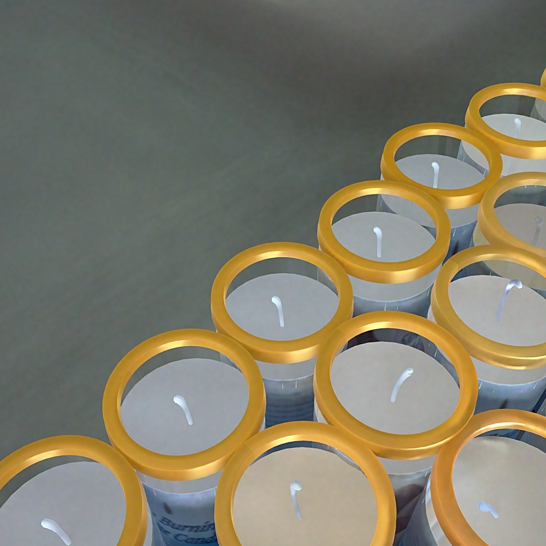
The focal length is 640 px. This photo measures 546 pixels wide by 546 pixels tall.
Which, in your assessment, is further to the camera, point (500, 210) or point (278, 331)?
point (500, 210)

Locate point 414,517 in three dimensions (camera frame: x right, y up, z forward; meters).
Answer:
(0.064, -0.110, 0.286)

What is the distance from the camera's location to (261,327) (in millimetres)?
325

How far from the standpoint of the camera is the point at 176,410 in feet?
0.966

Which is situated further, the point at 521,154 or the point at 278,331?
the point at 521,154

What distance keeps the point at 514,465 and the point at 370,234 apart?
146 millimetres

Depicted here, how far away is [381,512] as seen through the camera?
237mm

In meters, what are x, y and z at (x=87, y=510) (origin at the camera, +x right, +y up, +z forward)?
(-0.077, -0.099, 0.265)

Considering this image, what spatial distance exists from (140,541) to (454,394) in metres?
0.150

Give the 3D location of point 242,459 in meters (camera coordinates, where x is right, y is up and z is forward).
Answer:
(-0.012, -0.074, 0.251)

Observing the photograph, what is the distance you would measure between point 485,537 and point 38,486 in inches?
7.32

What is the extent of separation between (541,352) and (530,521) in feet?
0.232

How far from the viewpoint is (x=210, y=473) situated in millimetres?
254

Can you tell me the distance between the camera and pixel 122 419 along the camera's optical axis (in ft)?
0.951

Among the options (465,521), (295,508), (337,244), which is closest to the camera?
(465,521)

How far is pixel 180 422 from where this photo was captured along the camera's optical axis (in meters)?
0.290

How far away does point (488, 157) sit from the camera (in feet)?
1.230

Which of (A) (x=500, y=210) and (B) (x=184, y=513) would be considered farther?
(A) (x=500, y=210)

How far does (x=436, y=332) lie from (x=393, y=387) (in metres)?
0.034

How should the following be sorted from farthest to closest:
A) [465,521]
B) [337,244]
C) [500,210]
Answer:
[500,210] → [337,244] → [465,521]

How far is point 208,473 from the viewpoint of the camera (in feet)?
0.832

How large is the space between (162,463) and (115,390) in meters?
0.041

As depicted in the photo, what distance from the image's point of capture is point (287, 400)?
316mm
